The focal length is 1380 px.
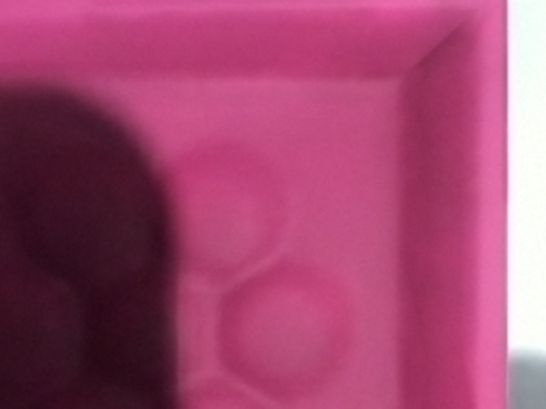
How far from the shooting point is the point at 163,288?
104mm

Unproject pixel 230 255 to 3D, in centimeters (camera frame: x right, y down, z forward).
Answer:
(-0.3, 0.4, 10.4)

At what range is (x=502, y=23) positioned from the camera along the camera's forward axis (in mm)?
104

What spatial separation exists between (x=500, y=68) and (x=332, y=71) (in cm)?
1.2

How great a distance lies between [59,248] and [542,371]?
0.08 metres

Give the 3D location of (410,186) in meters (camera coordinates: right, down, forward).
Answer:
(0.010, -0.001, 0.106)

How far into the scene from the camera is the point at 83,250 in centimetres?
10.4

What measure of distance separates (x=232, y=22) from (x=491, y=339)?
0.100 feet

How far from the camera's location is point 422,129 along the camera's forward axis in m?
0.11

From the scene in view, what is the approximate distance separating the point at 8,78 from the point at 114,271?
0.055 feet

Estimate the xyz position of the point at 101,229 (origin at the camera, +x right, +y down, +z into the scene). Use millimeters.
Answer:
(-13, 2, 104)

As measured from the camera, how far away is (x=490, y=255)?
10.4cm

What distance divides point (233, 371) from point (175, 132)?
0.02 meters

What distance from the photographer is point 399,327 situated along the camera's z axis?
4.19 inches

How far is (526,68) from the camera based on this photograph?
0.16 m

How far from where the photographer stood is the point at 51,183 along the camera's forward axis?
103 millimetres

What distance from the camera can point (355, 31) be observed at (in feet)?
0.34
